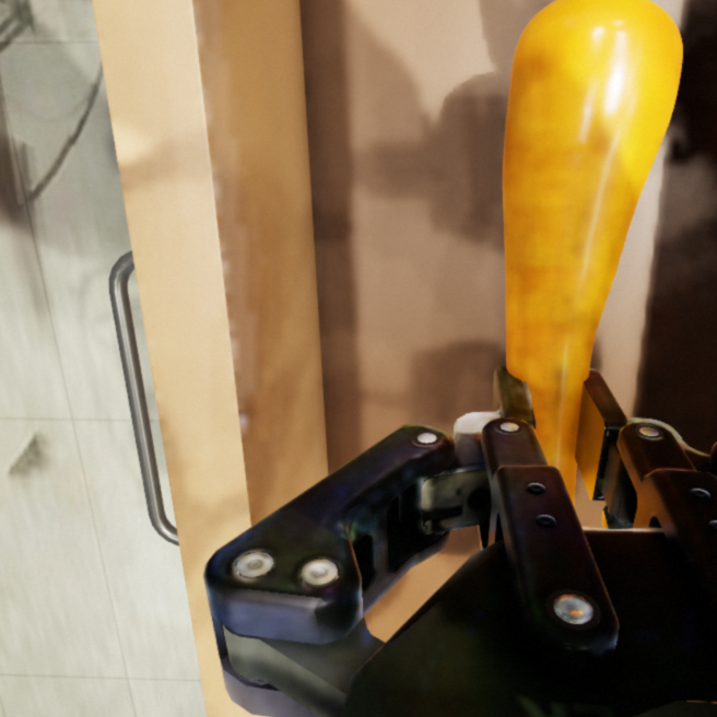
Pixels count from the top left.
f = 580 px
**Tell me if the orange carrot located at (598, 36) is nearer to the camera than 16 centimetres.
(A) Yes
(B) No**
(A) Yes

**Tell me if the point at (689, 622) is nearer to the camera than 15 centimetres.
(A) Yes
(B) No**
(A) Yes

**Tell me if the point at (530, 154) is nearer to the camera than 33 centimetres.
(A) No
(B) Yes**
(B) Yes

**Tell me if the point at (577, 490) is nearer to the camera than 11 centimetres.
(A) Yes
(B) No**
(B) No

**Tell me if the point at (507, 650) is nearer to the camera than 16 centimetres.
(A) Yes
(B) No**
(A) Yes

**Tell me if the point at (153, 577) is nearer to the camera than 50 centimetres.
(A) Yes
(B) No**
(B) No

